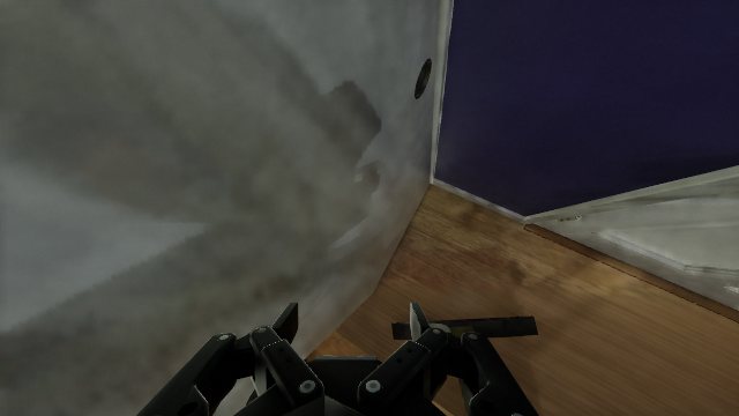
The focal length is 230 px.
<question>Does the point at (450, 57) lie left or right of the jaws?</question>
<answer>right</answer>
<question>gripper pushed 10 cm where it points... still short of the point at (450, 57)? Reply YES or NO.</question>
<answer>YES</answer>
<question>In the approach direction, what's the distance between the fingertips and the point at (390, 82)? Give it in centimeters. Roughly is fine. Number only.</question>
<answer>11</answer>
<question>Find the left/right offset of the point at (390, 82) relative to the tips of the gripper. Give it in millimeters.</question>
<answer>38 right</answer>
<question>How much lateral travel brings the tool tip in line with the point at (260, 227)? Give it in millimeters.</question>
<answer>82 left</answer>
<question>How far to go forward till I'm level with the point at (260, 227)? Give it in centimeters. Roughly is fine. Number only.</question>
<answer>1</answer>
